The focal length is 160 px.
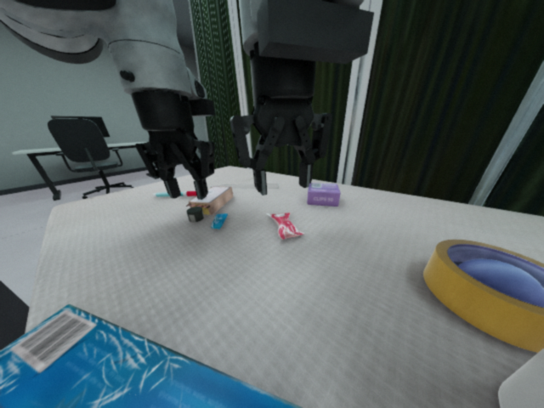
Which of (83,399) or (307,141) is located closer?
(83,399)

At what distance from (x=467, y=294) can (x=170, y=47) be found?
428 mm

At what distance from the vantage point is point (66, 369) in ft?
0.32

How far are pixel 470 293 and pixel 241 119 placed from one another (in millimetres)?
280

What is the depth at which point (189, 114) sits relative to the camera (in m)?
0.26

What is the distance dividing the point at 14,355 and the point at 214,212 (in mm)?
275

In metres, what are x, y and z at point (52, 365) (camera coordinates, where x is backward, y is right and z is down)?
(-0.099, -0.137, 0.101)

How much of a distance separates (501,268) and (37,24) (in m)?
0.52

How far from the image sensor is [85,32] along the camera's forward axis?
0.626ft

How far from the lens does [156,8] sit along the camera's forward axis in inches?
7.47

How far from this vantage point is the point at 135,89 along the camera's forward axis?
0.21m

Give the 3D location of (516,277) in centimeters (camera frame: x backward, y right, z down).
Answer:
(-14.2, 21.8, 6.6)

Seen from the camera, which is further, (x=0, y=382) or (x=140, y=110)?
(x=140, y=110)

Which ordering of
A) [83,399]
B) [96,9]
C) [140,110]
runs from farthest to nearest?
[140,110], [96,9], [83,399]

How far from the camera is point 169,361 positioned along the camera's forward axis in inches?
3.88

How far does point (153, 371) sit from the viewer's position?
0.10m

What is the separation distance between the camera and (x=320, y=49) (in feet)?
0.41

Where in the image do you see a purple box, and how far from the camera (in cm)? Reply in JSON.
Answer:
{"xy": [331, 193], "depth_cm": 36.2}
